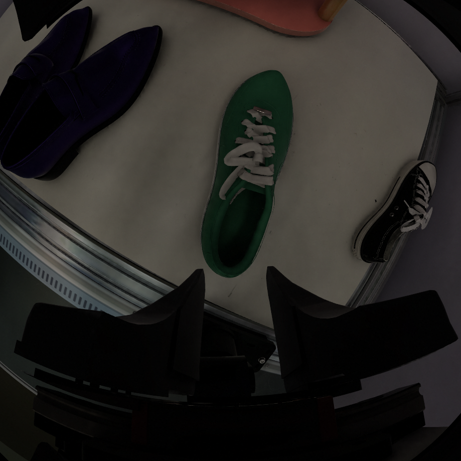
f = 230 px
How far ahead of the fingertips is the black shoe located at (365, 248), measured along the gripper's pointing direction? -> 10.9cm from the fingertips.
Still short of the purple shoe located at (97, 90) after the jaws advance 10cm straight ahead? -> Yes.
Lateral shift needed to align the end effector with the purple shoe located at (97, 90)? -> Maybe 17.4cm to the left.
